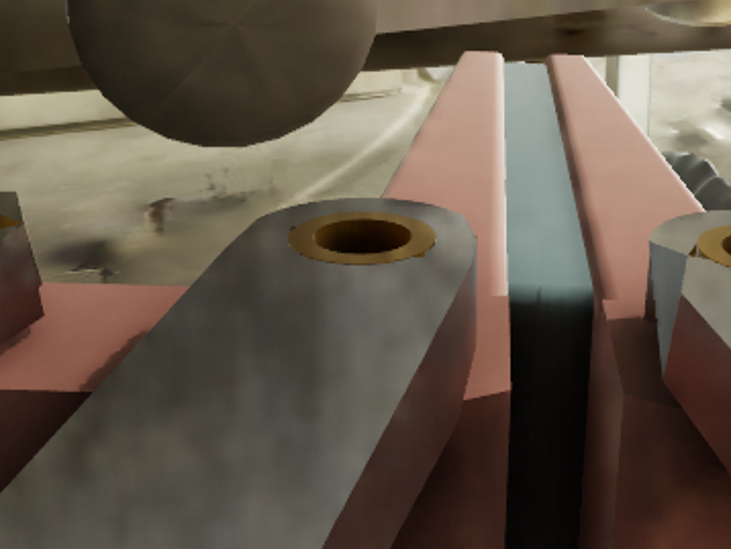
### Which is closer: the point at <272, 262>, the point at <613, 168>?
The point at <272, 262> sits closer.

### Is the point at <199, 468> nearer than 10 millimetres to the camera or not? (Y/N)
N

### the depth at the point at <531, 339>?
Around 53 millimetres.

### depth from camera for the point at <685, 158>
Around 1044 millimetres.

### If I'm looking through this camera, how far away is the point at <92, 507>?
The depth is 27 millimetres.

